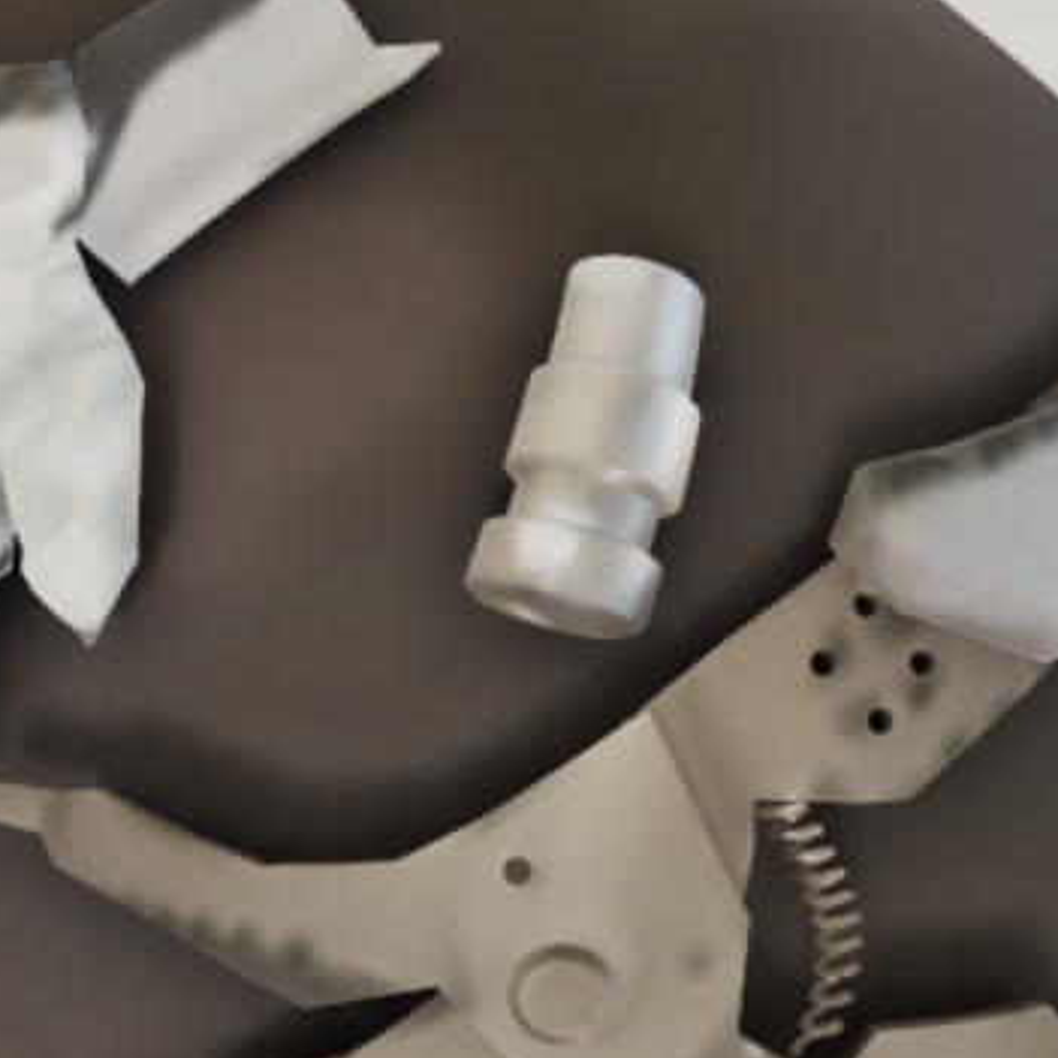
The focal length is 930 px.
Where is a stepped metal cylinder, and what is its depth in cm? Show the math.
Position in the image: (595, 444)
Edge pixels: (547, 626), (665, 265)
Apparent size = √((665 - 547)² + (626 - 265)²) = 380 px
Real size ≈ 3.5 cm
Distance = focal length × real size / apparent size = 930 × 3.5 / 380 = 8.6 cm
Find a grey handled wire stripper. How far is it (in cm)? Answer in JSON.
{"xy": [637, 929], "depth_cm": 7.0}
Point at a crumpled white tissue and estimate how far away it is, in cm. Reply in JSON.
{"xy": [10, 357], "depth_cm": 9.4}
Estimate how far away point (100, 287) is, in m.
0.110
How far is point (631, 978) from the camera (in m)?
0.068
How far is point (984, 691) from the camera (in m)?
0.076
